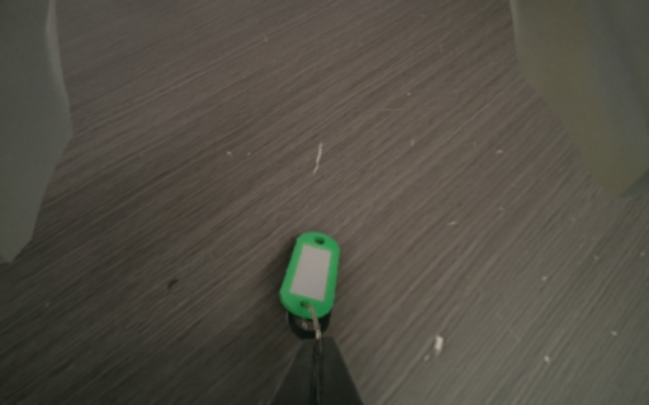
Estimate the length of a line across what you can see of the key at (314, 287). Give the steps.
True size ≈ 2.2 cm
Edge pixels: (282, 282), (334, 290)
Apparent size = √((334 - 282)² + (290 - 282)²) = 53 px
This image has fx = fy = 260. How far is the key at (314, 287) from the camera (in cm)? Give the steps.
Depth = focal length × true size / apparent size = 260 × 2.2 / 53 = 10.8 cm
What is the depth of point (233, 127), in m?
0.177
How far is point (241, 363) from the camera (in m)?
0.119
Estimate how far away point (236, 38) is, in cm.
21.6
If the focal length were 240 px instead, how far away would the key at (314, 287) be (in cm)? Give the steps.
Depth = focal length × true size / apparent size = 240 × 2.2 / 53 = 10.0 cm
